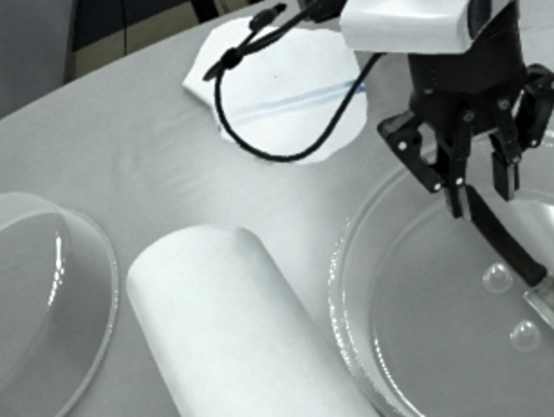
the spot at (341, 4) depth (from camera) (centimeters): 35.8
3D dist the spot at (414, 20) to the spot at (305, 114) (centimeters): 31.3
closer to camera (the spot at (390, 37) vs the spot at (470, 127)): spot at (390, 37)
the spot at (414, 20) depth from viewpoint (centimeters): 24.4
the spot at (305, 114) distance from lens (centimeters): 55.5
